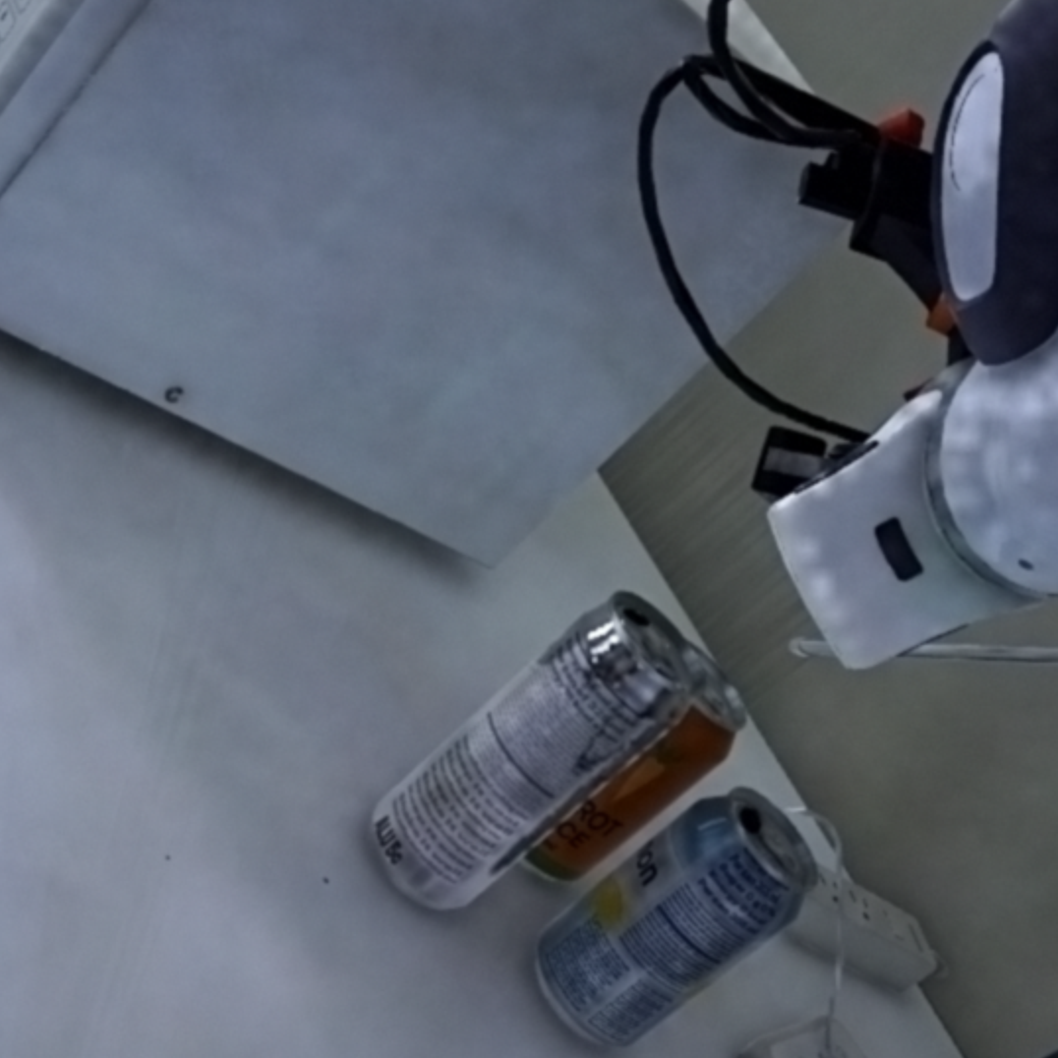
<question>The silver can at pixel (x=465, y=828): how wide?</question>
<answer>2.3 inches</answer>
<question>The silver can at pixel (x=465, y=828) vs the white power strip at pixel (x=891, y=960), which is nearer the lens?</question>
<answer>the silver can</answer>
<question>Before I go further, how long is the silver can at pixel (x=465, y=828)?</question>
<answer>6.3 inches</answer>
